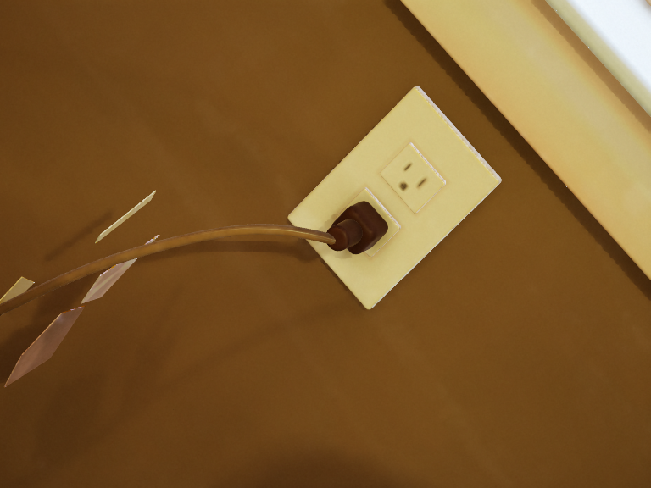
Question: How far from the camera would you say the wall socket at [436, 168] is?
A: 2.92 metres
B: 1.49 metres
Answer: B

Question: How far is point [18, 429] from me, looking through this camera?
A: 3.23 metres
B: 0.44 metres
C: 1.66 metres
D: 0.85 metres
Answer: C

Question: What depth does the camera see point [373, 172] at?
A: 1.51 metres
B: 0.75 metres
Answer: A

